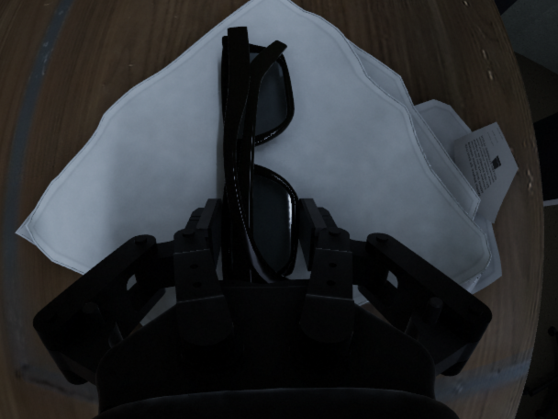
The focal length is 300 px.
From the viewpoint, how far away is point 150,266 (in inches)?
4.08

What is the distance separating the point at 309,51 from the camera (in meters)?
0.18

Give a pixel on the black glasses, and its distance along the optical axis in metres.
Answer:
(269, 218), 0.156 metres

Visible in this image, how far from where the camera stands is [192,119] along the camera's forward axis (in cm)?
17.1

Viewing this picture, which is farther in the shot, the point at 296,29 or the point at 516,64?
the point at 516,64

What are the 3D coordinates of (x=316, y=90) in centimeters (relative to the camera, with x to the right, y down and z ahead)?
(2.3, -7.4, 17.5)

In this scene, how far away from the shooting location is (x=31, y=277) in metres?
0.16

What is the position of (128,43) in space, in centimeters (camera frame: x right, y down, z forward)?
(-11.6, -12.7, 18.3)

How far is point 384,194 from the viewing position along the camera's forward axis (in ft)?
0.56

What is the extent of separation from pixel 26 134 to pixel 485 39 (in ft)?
1.39

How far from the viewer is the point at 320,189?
16.9cm

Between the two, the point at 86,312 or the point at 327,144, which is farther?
the point at 327,144

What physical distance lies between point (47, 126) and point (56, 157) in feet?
0.10

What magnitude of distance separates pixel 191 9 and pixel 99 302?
21.7 centimetres

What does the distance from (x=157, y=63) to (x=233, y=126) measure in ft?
0.36

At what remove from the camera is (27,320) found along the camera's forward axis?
15.8 centimetres

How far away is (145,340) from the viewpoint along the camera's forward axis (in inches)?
2.48
